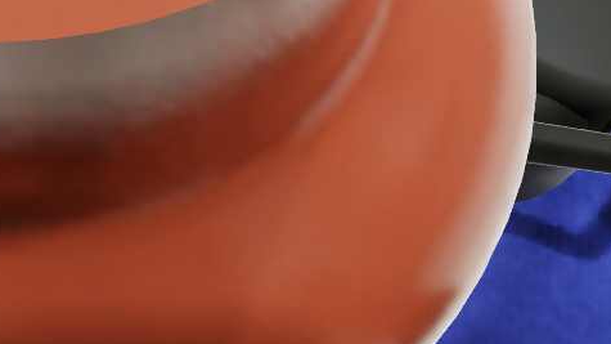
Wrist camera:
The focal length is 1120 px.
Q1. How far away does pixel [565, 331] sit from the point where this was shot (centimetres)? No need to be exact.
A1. It's about 24cm away.

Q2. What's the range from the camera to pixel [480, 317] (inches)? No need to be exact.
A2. I'd say 9in.

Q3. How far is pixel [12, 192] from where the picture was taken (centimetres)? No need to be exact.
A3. Depth: 6cm.

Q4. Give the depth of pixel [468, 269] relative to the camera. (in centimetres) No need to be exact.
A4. 8cm, roughly.

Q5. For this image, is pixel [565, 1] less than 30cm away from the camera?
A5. Yep

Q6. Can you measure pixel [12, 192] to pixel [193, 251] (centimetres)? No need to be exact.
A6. Somewhere around 1cm.

